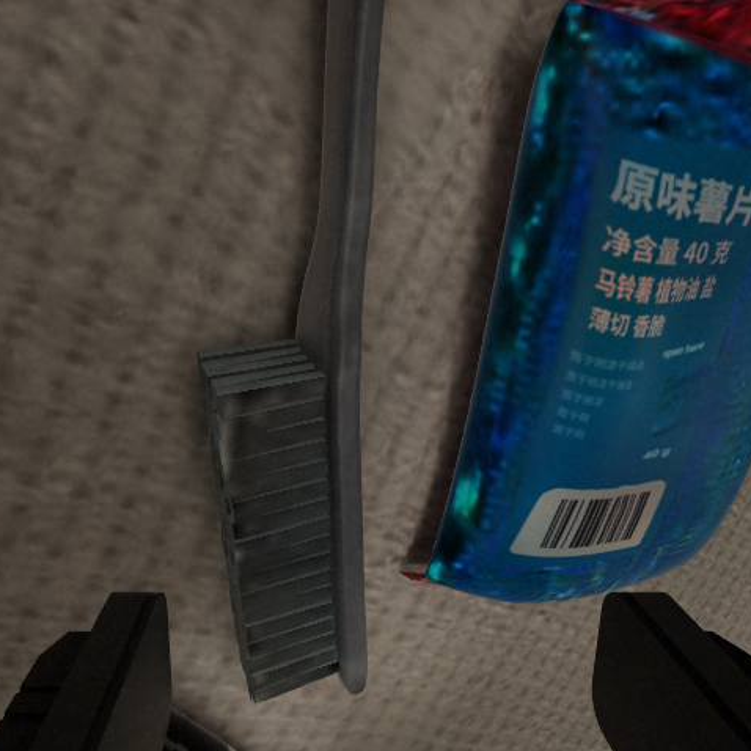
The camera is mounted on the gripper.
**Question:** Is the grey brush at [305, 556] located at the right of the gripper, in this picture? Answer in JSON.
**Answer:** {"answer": false}

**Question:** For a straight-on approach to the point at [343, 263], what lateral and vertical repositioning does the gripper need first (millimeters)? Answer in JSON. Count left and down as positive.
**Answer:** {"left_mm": 4, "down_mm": -51}

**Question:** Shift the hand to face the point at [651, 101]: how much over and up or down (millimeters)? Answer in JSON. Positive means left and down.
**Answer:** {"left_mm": -61, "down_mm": -83}

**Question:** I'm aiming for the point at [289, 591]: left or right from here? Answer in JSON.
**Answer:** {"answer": "left"}

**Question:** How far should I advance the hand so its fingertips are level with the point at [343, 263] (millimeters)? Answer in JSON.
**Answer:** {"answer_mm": 51}

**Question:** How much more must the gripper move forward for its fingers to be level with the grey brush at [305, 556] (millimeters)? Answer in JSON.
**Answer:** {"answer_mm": 55}

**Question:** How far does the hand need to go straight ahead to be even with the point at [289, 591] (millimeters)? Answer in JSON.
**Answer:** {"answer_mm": 54}

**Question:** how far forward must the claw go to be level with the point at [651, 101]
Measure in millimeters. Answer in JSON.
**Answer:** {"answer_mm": 66}

